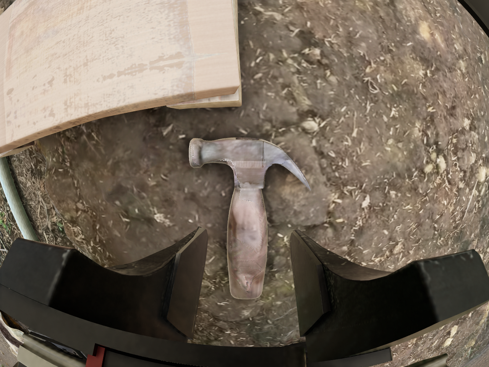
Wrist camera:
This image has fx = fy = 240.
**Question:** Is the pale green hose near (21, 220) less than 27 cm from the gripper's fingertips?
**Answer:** No.

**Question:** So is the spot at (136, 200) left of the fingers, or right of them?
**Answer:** left

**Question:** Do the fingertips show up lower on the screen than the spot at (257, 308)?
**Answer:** No.

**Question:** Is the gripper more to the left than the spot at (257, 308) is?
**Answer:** Yes.

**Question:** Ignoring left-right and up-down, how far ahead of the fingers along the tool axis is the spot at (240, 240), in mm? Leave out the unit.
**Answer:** 36

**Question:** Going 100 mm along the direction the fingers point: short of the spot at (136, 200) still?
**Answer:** No.

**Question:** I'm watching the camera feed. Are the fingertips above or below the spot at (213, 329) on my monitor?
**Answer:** Above.

